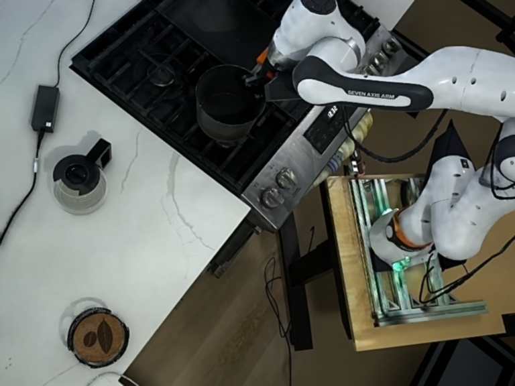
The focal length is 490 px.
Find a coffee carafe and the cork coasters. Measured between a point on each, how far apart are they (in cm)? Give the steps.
Coffee carafe: pixel (78, 180), depth ≈ 108.4 cm
Cork coasters: pixel (98, 338), depth ≈ 102.4 cm
Difference across the image ≈ 33.5 cm
Depth difference = 108.4 − 102.4 = 6.0 cm
Distance = √(difference across the image² + depth difference²) = √(33.5² + 6.0²) = 34.0 cm
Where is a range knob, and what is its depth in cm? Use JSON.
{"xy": [393, 45], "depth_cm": 152.4}
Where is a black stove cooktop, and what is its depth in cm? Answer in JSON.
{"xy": [125, 68], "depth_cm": 127.0}
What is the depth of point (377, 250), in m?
1.46
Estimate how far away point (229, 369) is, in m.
1.98
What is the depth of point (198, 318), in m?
2.02
